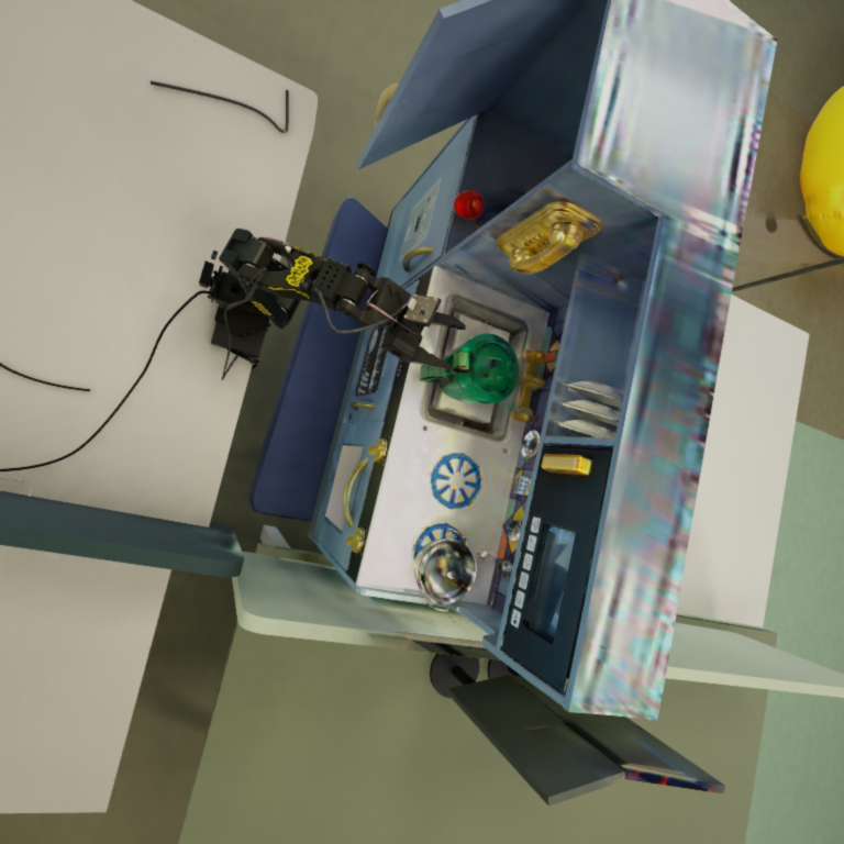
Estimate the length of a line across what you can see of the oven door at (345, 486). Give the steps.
Real size ≈ 25.4 cm
Opposite edges: (329, 554), (362, 422)
Size in the image = √((362 - 329)² + (554 - 422)²) = 136 px
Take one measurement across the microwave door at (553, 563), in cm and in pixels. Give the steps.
Real size ≈ 25.2 cm
Opposite edges: (533, 673), (576, 447)
Size in the image = √((576 - 533)² + (673 - 447)²) = 230 px
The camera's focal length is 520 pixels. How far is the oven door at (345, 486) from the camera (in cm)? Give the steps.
Depth = focal length · real size / size in the image = 520 · 25.4 / 136 = 97.1 cm
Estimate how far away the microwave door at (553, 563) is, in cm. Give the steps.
Depth = focal length · real size / size in the image = 520 · 25.2 / 230 = 57.0 cm
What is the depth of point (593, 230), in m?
0.60
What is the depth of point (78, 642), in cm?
77.7
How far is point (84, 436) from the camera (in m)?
0.78
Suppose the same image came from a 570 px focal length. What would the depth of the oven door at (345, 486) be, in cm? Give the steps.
Depth = focal length · real size / size in the image = 570 · 25.4 / 136 = 106.5 cm
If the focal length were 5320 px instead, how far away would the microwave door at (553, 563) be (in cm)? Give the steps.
Depth = focal length · real size / size in the image = 5320 · 25.2 / 230 = 582.9 cm
